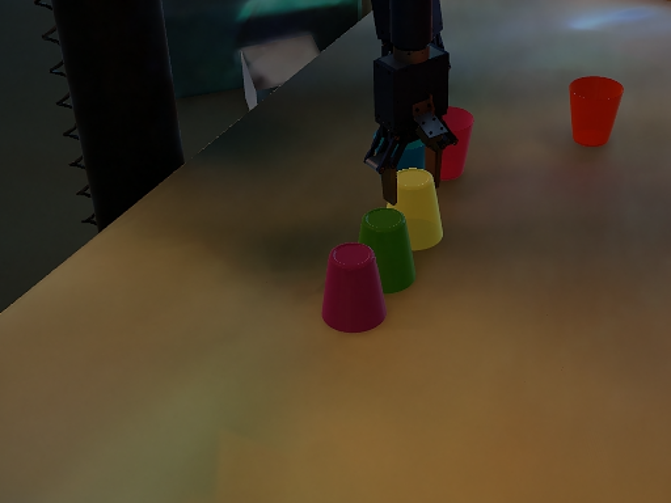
Relative to the camera, the magenta plastic cup @ (341, 311) sits at a depth of 1.21 m.
From where the picture was taken, the red plastic cup @ (589, 117) is about 1.52 m away.
Judging by eye, the point at (380, 8) is 1.40 m from the camera.
The point at (315, 47) has a depth from the camera of 3.25 m.
When the point at (326, 41) and the point at (392, 186) are compared by camera distance, the farther is the point at (326, 41).
